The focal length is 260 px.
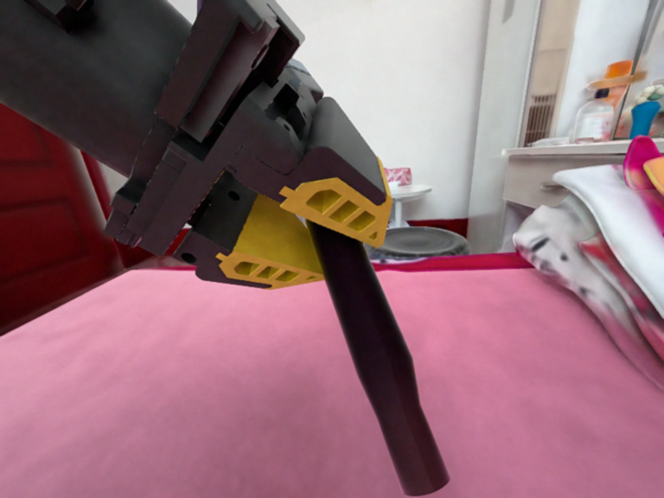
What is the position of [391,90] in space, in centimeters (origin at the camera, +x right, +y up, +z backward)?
(36.3, 97.1, -159.3)

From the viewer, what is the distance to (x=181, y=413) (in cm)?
17.6

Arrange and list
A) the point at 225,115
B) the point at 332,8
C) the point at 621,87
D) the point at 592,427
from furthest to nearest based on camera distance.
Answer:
the point at 332,8 > the point at 621,87 > the point at 592,427 > the point at 225,115

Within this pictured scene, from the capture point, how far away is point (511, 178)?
3.204 ft

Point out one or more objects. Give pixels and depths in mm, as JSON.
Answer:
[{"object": "dark cylinder", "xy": [347, 291], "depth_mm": 114}, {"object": "clear bottle", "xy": [587, 118], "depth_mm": 833}, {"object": "small blue vase", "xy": [646, 117], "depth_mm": 758}]

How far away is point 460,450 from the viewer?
14.3cm

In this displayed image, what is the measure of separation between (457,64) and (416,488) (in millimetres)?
1962

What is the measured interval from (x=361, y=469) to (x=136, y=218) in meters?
0.159

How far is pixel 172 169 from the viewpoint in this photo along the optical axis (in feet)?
0.252

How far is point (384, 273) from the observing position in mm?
359

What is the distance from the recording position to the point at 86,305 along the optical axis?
1.086 feet

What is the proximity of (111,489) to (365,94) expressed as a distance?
186.4 centimetres

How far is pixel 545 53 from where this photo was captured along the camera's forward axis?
945 mm

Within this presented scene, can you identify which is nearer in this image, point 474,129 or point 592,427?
point 592,427

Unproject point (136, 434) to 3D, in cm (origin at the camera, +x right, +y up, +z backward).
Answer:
(-12.4, -11.7, -16.4)

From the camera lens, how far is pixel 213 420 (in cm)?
17.0

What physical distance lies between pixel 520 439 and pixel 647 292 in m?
0.142

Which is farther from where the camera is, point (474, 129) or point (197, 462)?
point (474, 129)
